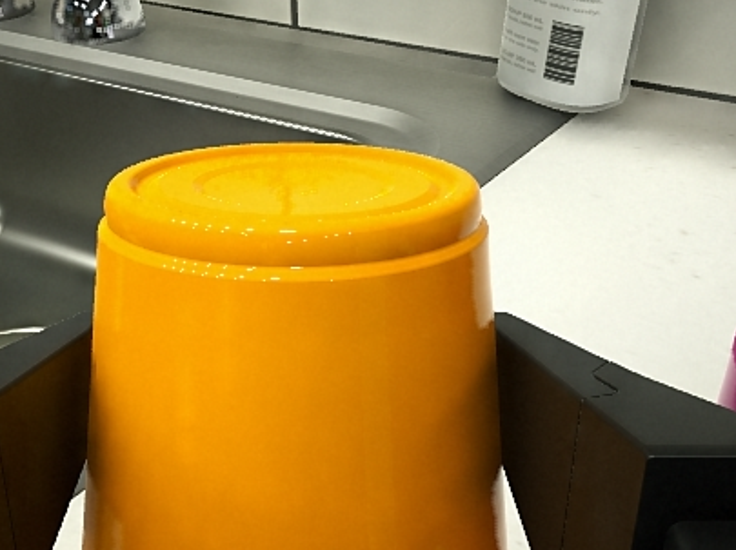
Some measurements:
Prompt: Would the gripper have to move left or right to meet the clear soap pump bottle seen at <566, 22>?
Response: Right.

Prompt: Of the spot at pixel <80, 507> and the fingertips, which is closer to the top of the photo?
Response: The fingertips are closer to the top edge than the spot at pixel <80, 507>.

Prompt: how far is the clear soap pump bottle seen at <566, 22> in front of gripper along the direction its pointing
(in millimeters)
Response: Around 385 millimeters forward.

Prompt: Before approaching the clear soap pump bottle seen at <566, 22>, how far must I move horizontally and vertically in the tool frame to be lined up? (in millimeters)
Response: You'd move 124 millimeters right and 70 millimeters down.

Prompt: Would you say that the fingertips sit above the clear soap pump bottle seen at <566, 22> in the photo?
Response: No.

